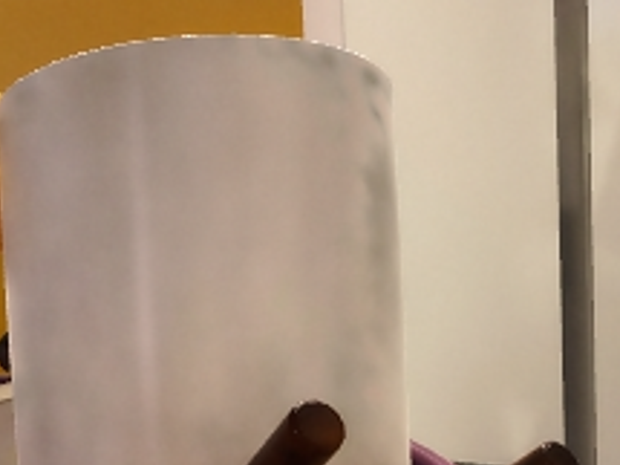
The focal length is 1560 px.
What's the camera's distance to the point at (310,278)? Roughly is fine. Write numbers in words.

Twenty-four centimetres

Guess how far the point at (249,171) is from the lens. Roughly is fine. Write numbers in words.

Twenty-four centimetres

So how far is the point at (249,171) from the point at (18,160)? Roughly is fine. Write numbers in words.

Four centimetres

